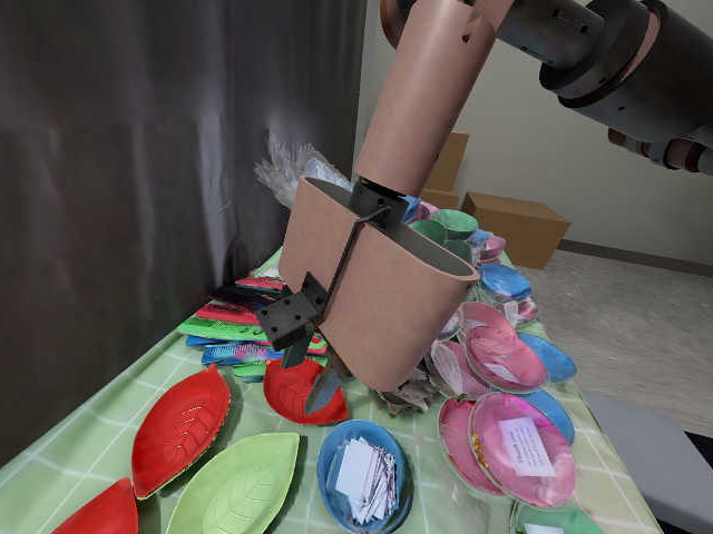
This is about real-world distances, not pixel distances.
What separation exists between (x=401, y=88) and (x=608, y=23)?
0.15 meters

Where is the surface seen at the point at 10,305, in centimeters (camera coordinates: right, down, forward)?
(-27.1, 2.9, 19.0)

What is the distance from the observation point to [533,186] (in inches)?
64.87

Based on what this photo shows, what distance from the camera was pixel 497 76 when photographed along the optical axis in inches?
55.68

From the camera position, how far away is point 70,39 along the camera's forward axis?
190 mm

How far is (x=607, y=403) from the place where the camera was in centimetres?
70.2

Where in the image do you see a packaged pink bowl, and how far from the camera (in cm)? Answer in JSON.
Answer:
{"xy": [517, 431], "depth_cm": 22.7}

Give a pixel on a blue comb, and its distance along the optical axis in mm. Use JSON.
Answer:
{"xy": [198, 343], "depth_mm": 333}

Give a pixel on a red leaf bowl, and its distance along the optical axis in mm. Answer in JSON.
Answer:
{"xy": [172, 415], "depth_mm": 256}

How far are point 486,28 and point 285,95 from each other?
18.79 inches

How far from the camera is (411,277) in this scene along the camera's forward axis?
11.7 cm

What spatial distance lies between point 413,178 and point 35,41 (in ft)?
0.93

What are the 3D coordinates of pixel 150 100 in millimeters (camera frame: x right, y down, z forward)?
(-210, -171, 251)

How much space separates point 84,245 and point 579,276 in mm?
2001

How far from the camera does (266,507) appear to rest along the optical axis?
212mm

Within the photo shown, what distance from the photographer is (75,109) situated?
0.20 m

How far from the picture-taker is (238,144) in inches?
15.38

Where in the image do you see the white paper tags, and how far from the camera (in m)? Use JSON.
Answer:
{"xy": [365, 494], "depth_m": 0.207}

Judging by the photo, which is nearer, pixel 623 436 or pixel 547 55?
pixel 547 55

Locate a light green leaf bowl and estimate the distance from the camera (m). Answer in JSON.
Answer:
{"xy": [227, 496], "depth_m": 0.217}

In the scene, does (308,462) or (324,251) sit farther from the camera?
(308,462)

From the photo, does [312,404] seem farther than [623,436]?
No
